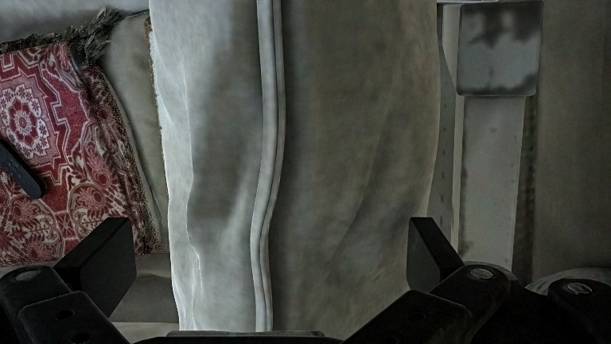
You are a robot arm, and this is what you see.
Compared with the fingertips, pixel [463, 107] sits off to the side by 2.7 inches to the right.
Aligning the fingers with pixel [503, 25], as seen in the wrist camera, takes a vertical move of 2.6 inches up.
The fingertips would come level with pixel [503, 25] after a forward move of 0.5 inches.
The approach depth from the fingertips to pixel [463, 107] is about 0.9 inches.
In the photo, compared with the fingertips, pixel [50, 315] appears lower.
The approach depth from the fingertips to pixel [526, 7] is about 0.4 inches.
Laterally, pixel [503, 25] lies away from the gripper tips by 3.0 inches to the right.
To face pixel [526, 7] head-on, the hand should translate 3.2 inches to the right and 2.8 inches up.
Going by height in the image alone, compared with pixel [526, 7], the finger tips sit lower.
